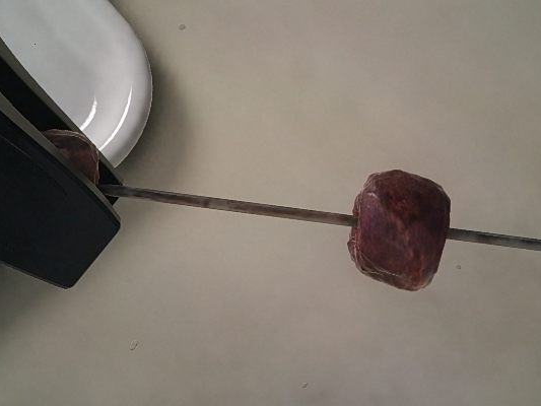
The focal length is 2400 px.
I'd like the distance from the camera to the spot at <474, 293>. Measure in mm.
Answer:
675 millimetres.
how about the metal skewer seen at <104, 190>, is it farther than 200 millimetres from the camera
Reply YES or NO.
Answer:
YES.
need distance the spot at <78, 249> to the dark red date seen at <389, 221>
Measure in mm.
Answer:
71 millimetres.
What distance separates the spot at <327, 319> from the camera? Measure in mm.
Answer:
675 millimetres.
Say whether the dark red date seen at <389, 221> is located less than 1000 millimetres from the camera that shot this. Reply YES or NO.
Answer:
YES.
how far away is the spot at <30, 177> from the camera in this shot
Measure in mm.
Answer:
537 millimetres.
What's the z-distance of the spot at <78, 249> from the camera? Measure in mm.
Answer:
544 millimetres.
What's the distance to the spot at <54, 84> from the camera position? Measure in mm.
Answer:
697 millimetres.
